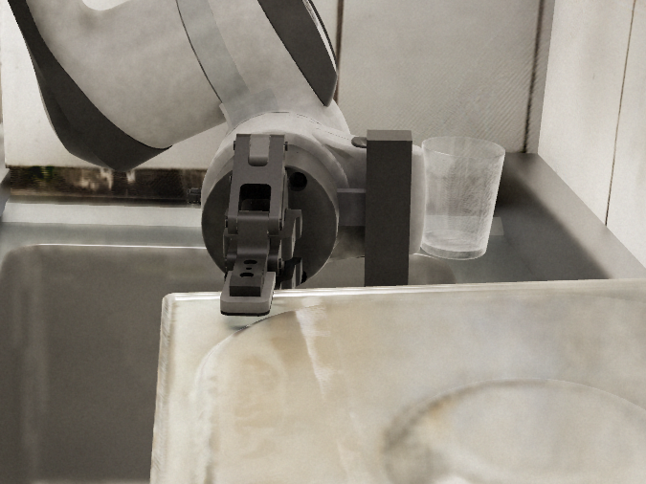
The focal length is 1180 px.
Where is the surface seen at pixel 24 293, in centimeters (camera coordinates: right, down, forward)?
(-26.8, 4.6, 105.7)

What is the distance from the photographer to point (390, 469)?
1.284 ft

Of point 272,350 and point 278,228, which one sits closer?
point 272,350

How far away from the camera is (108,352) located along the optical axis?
109.3cm

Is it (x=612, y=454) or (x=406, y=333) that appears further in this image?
(x=406, y=333)

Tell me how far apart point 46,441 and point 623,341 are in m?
0.750

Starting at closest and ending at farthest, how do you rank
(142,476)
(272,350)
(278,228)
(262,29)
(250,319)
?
(272,350) < (250,319) < (278,228) < (262,29) < (142,476)

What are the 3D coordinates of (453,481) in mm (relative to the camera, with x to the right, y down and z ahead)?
(41, 76, 372)

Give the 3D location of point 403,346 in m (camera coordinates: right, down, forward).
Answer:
(0.033, 0.043, 0.485)

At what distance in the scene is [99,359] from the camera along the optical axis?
109.4 centimetres

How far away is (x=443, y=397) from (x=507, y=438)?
0.121 feet

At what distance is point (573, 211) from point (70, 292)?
1.488ft

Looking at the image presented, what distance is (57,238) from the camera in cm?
106.6

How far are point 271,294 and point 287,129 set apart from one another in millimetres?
169

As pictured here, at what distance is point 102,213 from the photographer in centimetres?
111.8

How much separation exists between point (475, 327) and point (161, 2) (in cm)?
32.9

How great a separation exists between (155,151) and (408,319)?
301 mm

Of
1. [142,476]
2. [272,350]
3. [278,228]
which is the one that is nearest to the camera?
[272,350]

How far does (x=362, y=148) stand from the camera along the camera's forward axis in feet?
2.218

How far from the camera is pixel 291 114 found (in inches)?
28.03

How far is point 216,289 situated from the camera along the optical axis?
1.082 meters

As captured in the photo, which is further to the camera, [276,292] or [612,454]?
[276,292]

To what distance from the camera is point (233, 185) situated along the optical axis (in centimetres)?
56.5
